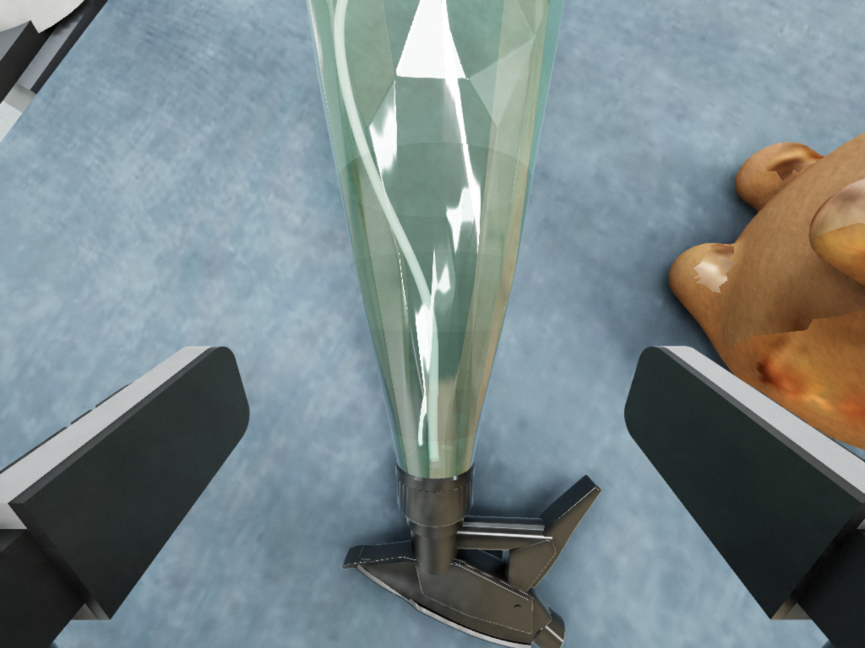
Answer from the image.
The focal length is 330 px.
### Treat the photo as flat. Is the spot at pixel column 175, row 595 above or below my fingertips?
Below

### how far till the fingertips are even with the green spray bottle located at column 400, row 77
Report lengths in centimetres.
4.6 centimetres

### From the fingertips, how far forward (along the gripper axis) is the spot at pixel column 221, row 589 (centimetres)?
1.9 centimetres

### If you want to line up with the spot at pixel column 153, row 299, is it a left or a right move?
Left

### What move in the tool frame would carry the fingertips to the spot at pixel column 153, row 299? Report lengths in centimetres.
Left 14.1 centimetres; down 1.6 centimetres; forward 8.9 centimetres

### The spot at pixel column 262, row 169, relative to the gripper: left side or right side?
Left

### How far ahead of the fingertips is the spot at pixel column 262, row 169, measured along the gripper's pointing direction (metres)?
0.126 metres

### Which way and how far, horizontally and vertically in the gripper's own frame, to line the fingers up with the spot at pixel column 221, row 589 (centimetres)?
Left 9.5 centimetres; down 12.7 centimetres

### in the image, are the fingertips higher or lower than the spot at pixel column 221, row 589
Higher

